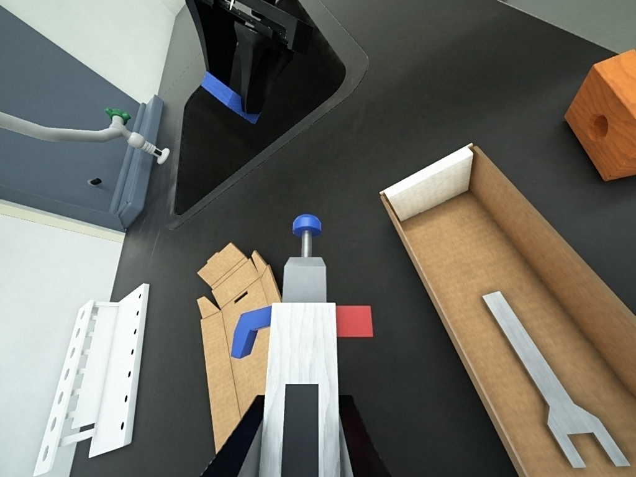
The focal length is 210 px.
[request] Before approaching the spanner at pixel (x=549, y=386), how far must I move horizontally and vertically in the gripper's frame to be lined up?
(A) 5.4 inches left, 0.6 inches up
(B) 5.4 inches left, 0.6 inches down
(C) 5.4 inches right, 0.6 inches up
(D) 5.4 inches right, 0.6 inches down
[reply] D
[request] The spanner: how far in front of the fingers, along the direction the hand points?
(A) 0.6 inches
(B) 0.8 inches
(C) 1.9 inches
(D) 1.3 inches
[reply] D
